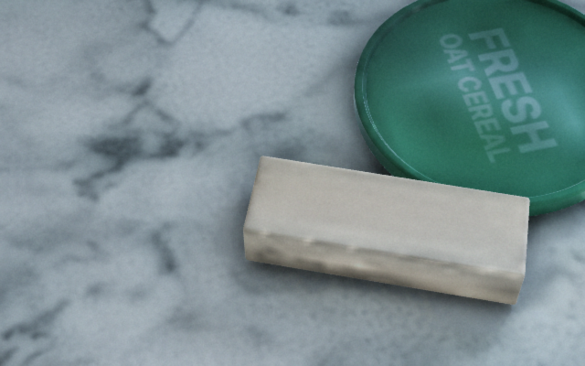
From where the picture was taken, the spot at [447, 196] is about 302 millimetres away.
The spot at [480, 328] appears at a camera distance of 297 millimetres.
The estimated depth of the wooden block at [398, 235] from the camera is 295 millimetres.
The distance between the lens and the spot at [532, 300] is 302 millimetres.
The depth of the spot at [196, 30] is 360 millimetres.
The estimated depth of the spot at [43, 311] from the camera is 302 millimetres.
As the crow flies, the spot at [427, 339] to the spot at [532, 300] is 31 millimetres.
